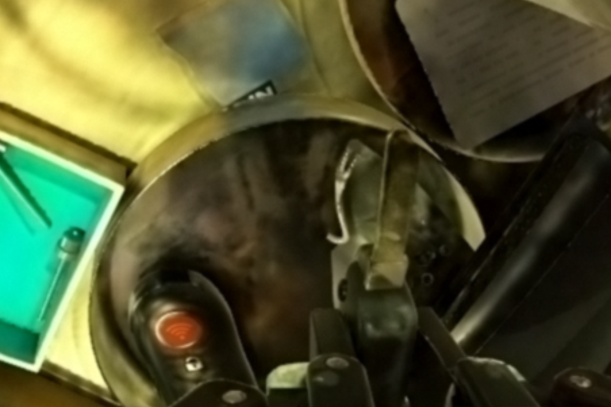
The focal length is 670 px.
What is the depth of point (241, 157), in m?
0.20
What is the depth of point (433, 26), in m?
0.18
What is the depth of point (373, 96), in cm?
19.5
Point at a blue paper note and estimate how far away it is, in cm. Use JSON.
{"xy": [222, 45], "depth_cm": 17.7}
